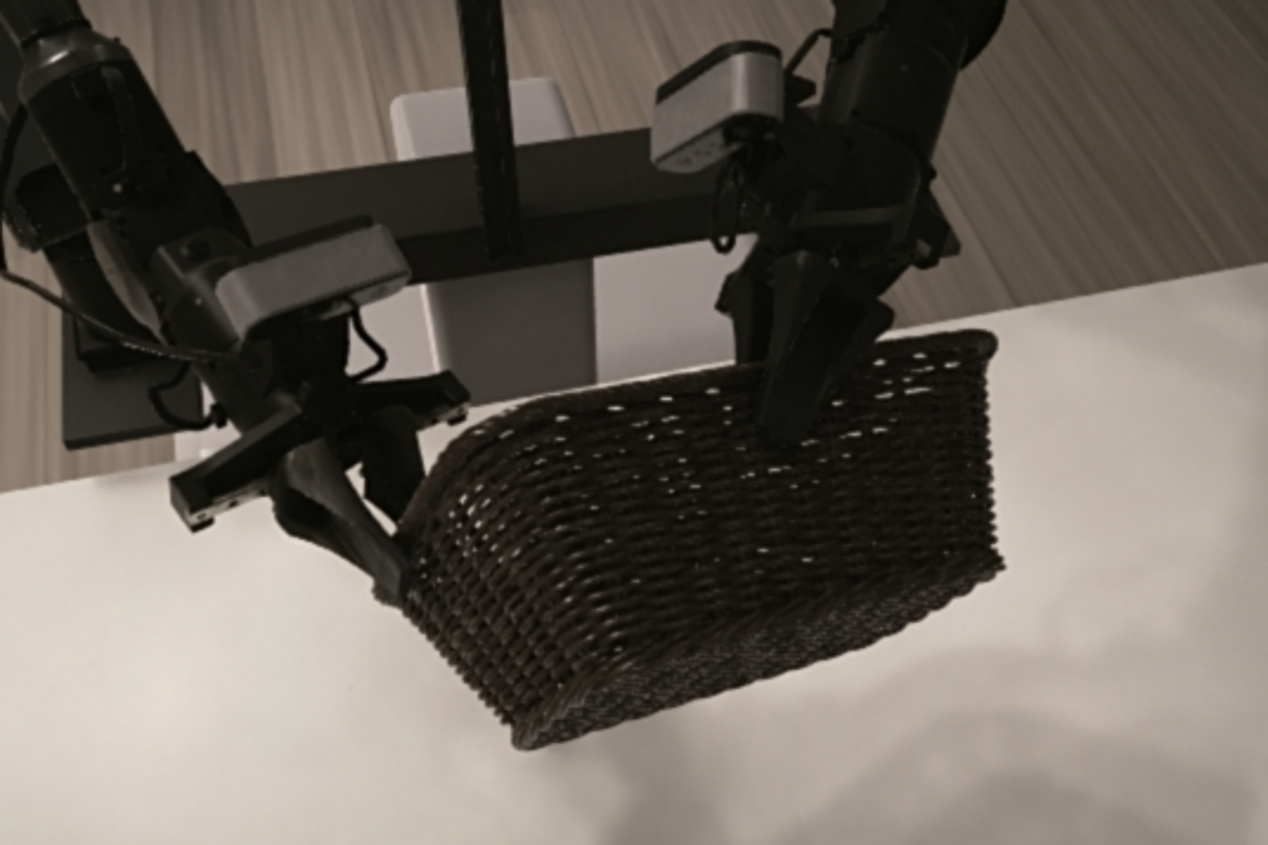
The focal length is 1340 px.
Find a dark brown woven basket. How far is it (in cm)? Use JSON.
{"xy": [507, 635], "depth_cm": 56.4}
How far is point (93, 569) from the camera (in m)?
0.940
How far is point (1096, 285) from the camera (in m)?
2.248
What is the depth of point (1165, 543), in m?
0.993
